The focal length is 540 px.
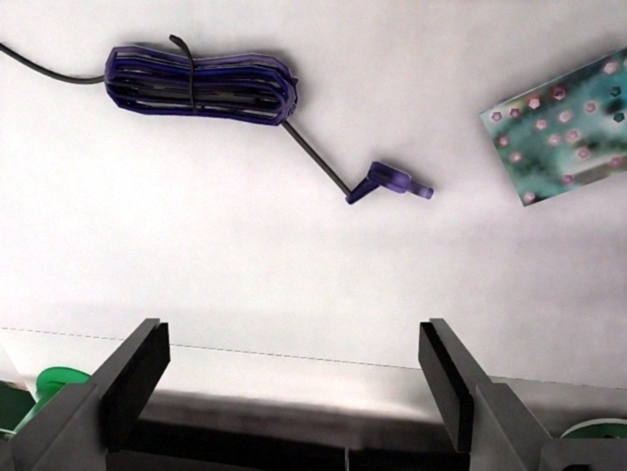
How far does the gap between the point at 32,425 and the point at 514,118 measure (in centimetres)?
17.4

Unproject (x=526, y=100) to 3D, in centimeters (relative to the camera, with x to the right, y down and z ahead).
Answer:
(7.5, -4.7, 19.0)

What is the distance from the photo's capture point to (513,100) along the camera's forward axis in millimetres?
191

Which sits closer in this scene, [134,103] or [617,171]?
[617,171]

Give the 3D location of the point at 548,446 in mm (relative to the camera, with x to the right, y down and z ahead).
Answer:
(34, 31, 79)

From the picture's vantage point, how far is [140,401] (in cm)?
13.2

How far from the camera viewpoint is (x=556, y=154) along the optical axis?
0.197m

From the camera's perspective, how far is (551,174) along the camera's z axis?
20.2 cm

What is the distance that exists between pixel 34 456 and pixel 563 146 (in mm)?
186

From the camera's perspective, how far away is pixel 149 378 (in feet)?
0.458

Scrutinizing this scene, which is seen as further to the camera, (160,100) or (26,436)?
(160,100)

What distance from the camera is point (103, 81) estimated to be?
0.795ft

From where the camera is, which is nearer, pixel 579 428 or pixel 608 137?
pixel 608 137

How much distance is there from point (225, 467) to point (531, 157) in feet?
0.722

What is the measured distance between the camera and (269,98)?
21.9 centimetres

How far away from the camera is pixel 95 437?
0.367 ft

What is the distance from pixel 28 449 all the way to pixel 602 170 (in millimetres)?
195
